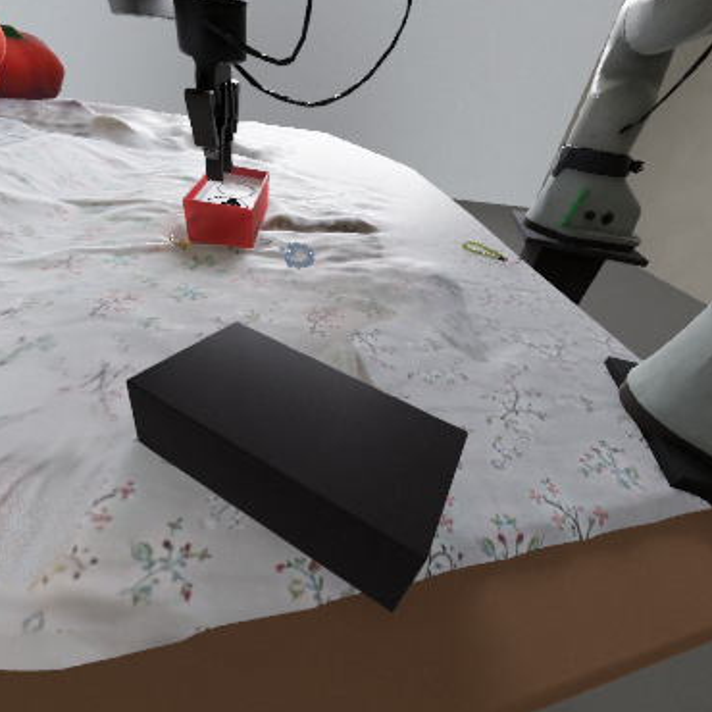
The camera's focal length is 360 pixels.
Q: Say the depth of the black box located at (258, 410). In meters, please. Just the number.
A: 0.20
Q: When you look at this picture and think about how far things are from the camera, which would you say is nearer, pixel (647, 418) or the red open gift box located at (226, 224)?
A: pixel (647, 418)
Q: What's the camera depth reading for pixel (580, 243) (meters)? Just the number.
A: 0.78
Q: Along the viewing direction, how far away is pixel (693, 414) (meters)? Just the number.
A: 0.31
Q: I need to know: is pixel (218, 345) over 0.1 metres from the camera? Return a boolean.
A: True
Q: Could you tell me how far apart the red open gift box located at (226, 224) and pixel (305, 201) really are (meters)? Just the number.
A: 0.27
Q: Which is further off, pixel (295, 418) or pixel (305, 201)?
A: pixel (305, 201)
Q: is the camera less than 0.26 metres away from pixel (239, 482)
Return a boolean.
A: True
